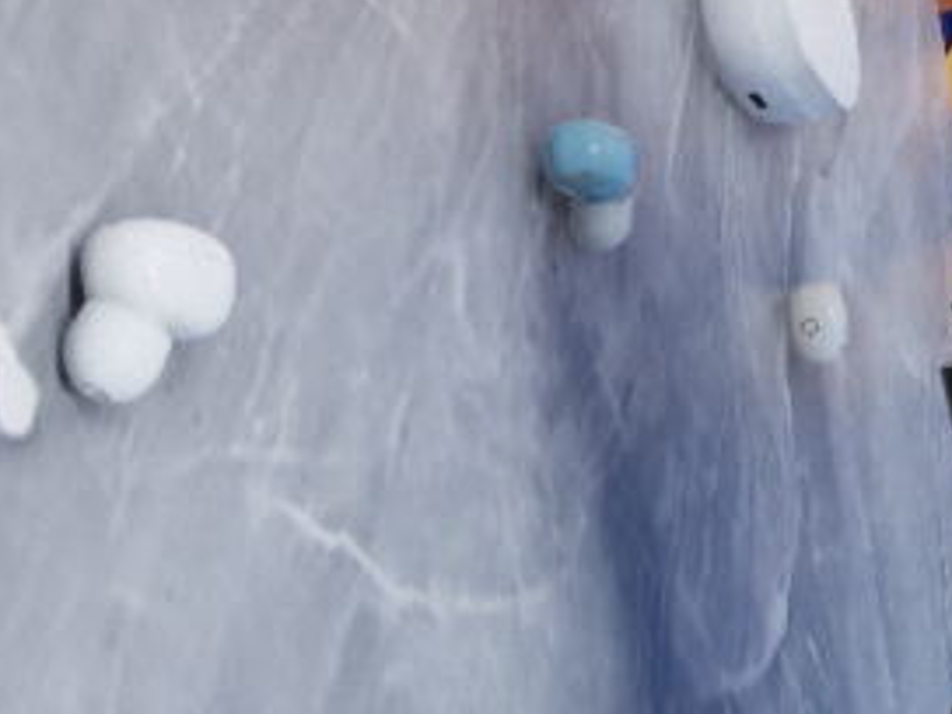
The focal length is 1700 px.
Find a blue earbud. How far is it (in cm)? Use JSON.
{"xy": [579, 145], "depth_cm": 31.9}
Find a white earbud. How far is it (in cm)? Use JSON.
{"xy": [810, 330], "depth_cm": 43.4}
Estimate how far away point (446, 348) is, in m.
0.287
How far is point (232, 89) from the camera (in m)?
0.244
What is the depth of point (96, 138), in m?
0.217
